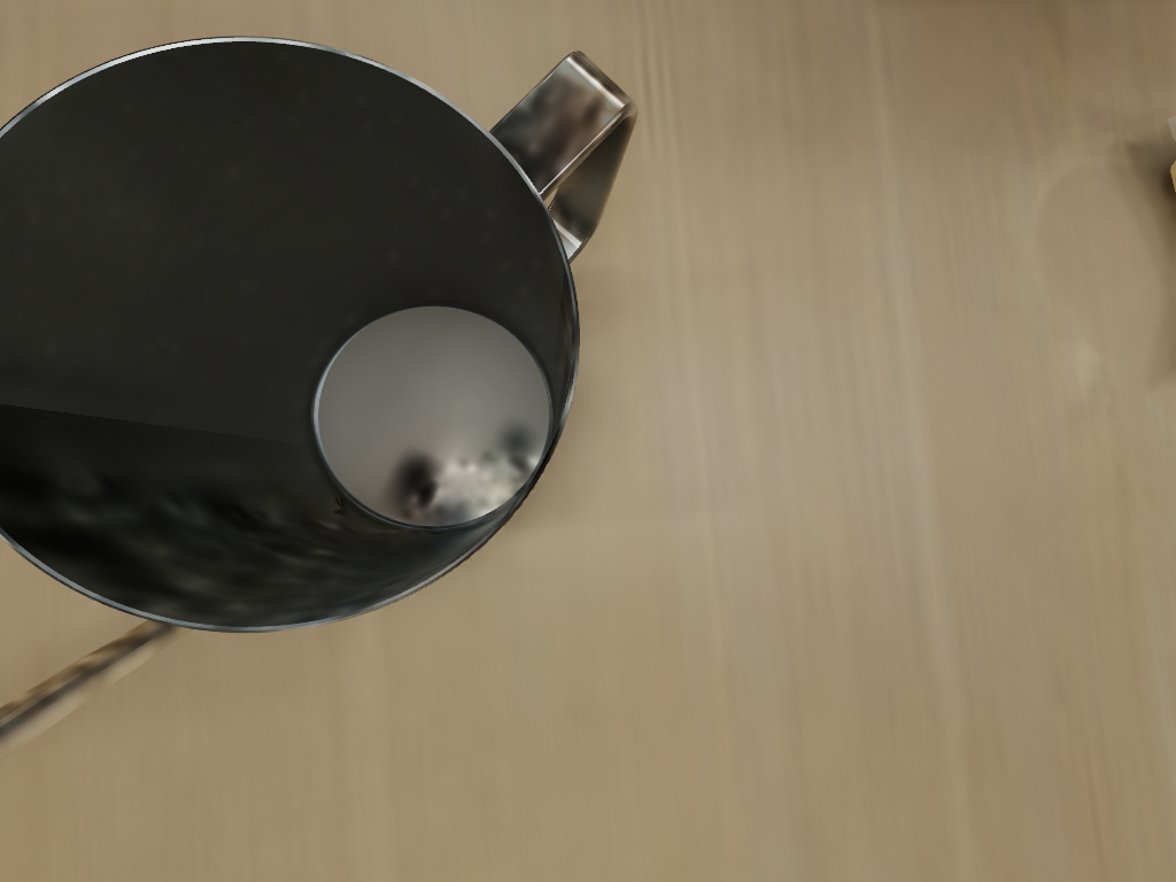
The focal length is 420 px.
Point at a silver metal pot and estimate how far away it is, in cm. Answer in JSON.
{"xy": [227, 384], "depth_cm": 8.3}
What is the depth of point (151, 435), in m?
0.063
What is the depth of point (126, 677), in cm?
10.8
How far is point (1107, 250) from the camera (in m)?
0.164
